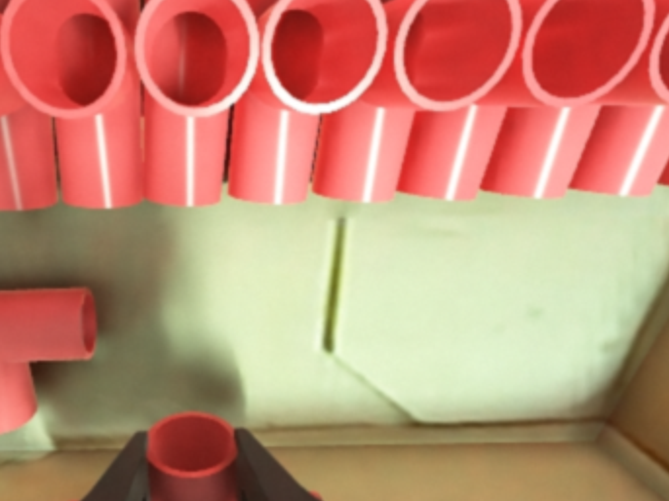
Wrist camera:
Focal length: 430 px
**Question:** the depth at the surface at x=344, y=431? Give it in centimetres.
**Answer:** Approx. 18.6 centimetres

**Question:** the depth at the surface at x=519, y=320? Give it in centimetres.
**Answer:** Approx. 19.3 centimetres

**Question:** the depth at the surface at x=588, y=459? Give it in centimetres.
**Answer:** Approx. 21.5 centimetres

